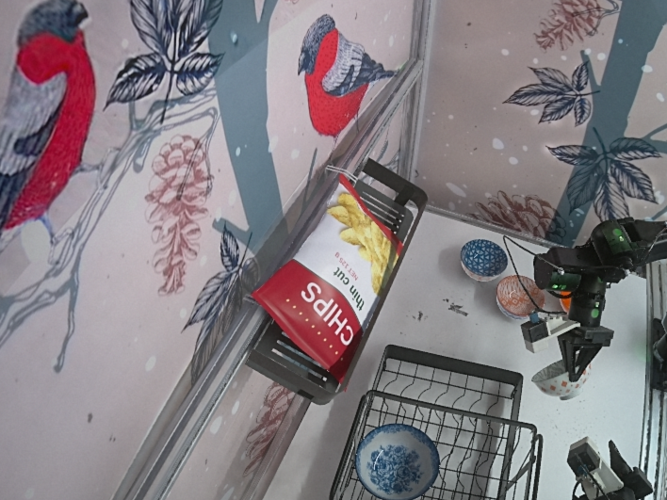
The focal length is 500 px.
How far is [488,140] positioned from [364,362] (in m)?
0.610

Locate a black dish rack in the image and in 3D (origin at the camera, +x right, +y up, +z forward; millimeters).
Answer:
[507,377], at (346, -258, 929)

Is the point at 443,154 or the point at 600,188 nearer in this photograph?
the point at 600,188

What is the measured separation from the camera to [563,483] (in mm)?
819

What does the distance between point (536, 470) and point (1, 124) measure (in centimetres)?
69.5

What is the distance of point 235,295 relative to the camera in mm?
647

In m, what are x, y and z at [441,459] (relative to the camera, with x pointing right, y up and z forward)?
(0.202, -0.402, 0.874)

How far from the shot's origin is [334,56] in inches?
28.39

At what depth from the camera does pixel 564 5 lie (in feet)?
2.718

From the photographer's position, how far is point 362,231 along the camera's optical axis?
0.704 m

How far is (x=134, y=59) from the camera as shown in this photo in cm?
34.7

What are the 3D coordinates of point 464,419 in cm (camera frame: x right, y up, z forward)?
(25.9, -34.1, 92.6)

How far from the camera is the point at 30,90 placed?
0.859ft

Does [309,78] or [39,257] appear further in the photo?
[309,78]

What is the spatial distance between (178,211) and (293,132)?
0.846 feet

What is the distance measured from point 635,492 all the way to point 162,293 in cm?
65.4

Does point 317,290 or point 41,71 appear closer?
point 41,71

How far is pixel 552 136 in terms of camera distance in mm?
1061

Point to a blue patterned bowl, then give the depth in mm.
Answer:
(478,252), 1184 mm
